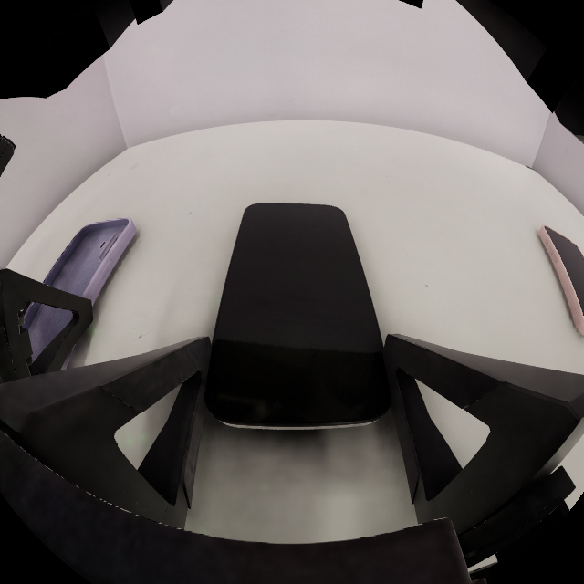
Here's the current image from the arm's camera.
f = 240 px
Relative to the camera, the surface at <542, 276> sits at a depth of 13.3 cm.
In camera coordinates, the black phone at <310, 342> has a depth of 9.6 cm.
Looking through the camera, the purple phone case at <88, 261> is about 15.0 cm away.
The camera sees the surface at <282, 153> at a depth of 27.2 cm.
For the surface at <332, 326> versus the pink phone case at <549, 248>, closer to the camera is the surface at <332, 326>.
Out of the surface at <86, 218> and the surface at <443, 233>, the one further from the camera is the surface at <86, 218>.
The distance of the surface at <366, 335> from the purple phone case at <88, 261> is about 20.9 cm.
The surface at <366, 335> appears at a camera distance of 9.9 cm.
